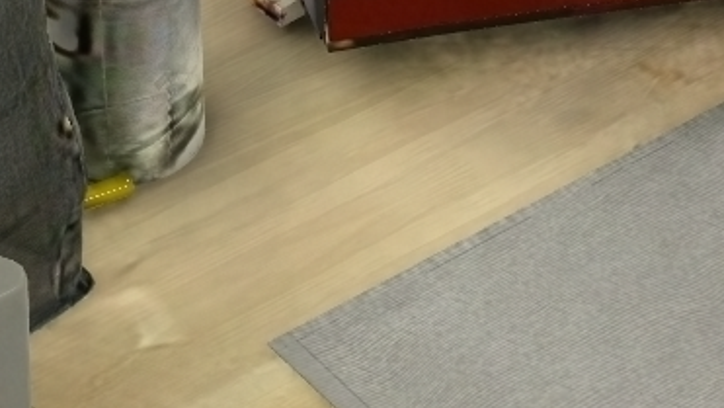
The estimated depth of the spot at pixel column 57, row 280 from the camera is 9.8 feet.
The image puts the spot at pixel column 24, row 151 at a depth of 9.6 feet.
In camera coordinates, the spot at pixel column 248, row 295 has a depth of 9.9 feet.
